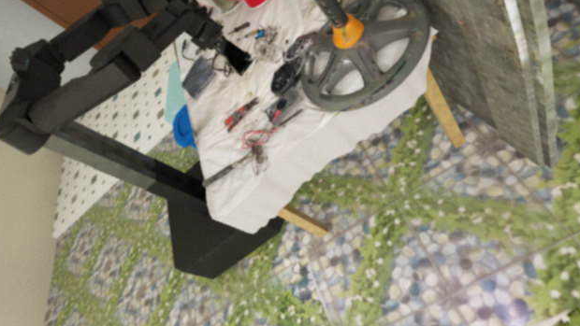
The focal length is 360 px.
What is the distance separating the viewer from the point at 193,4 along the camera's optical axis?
1.286 m

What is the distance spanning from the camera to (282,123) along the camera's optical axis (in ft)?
3.767

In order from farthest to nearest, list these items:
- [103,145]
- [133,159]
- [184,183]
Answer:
[184,183] → [133,159] → [103,145]

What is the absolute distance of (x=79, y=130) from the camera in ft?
4.636

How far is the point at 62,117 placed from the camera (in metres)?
1.053

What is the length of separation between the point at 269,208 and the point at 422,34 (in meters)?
0.702

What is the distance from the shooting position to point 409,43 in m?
0.952

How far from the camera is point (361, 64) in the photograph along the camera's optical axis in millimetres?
1001

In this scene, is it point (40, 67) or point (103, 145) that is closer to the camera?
point (40, 67)

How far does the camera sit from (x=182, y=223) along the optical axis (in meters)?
1.932

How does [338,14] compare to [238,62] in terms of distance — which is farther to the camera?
[238,62]

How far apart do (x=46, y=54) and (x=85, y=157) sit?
1.292 ft

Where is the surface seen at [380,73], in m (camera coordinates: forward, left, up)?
(0.968, -0.243, 0.240)

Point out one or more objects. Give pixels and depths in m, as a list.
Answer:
- black round motor cover (278,84): 1.243 m
- black multimeter (281,106): 1.170 m
- grey cloth (195,80): 1.600 m

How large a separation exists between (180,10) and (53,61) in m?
0.633

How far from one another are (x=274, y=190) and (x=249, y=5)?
89.8 cm

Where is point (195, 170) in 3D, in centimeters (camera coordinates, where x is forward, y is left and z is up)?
(207.4, 55.1, -4.7)

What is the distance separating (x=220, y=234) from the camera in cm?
171.8
